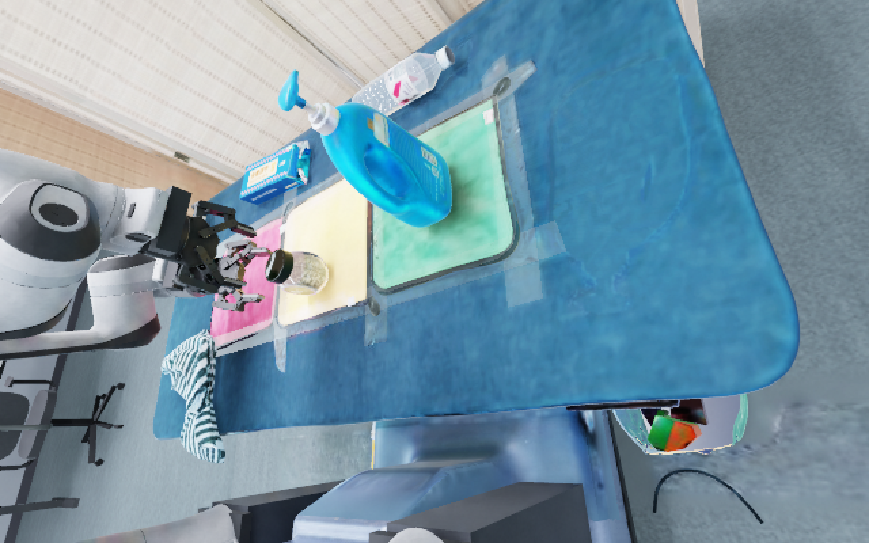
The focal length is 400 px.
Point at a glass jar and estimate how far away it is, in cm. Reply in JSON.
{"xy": [303, 270], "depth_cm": 73.1}
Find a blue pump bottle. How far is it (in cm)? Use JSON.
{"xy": [386, 152], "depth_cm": 52.7}
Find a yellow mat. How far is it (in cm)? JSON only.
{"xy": [357, 223], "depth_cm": 77.9}
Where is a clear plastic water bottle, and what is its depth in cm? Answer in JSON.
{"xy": [405, 90], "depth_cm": 73.0}
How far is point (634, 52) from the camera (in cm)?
52.3
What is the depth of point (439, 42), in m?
0.78
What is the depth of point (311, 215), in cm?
89.0
